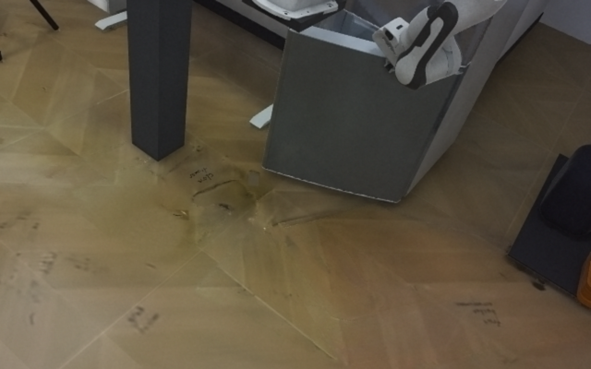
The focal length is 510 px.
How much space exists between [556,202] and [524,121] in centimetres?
77.4

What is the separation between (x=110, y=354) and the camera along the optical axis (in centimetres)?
138.8

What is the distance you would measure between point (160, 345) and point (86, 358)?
19.3cm

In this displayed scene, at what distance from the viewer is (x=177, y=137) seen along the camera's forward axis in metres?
1.951

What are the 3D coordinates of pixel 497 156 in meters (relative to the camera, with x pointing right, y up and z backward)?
(0.941, 0.131, -2.381)

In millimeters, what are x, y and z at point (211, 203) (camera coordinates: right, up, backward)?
(-301, -68, -1838)

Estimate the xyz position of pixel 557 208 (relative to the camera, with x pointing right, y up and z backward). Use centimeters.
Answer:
(103.0, -9.6, -201.0)

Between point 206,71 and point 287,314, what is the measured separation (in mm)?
1307

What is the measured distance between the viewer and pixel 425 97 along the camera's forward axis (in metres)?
1.621

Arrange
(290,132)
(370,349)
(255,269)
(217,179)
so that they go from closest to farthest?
(370,349), (255,269), (290,132), (217,179)

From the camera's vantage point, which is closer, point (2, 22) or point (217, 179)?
point (217, 179)

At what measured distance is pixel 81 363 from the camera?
1358 millimetres

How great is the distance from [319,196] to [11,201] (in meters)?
1.068

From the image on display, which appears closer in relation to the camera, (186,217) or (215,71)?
(186,217)

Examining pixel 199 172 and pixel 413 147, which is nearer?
pixel 413 147

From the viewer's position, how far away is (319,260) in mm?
1751

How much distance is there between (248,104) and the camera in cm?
228.9

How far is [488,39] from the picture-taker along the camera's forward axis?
161.3 centimetres

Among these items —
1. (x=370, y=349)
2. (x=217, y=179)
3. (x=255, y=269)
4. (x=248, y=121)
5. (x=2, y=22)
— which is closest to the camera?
(x=370, y=349)

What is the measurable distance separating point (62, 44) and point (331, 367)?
1.859 m

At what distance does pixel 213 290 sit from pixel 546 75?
2.493 metres

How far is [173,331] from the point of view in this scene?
1.469 meters

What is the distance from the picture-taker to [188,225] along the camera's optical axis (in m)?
1.748
